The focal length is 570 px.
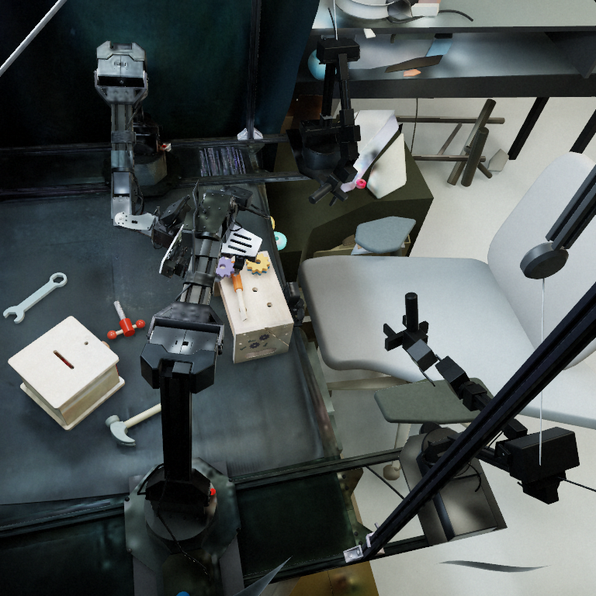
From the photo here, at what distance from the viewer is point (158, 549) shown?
100.0cm

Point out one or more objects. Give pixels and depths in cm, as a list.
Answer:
- wooden box (67, 341): 113.0 cm
- hammer (117, 426): 112.6 cm
- wrench (20, 310): 127.3 cm

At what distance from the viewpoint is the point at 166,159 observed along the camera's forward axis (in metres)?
1.59

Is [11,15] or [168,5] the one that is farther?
[168,5]

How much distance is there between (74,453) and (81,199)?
2.328 ft

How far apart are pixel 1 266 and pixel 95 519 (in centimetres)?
66.8

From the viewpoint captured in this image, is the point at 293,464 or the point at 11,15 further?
the point at 11,15

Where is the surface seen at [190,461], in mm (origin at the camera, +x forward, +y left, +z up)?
(881, 168, -255)

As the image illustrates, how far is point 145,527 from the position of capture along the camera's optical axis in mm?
1019

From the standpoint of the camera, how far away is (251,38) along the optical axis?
4.773 feet

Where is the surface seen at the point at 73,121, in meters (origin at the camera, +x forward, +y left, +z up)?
(1.594, 0.633, 0.498)

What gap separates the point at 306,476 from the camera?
1124 mm

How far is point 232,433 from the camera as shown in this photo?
1.17 meters

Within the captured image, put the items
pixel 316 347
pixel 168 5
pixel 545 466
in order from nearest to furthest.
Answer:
pixel 545 466, pixel 168 5, pixel 316 347

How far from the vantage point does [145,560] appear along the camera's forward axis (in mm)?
987

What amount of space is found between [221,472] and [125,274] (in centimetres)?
55.7

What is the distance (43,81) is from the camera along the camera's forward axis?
144.4cm

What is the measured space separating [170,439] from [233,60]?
3.558 feet
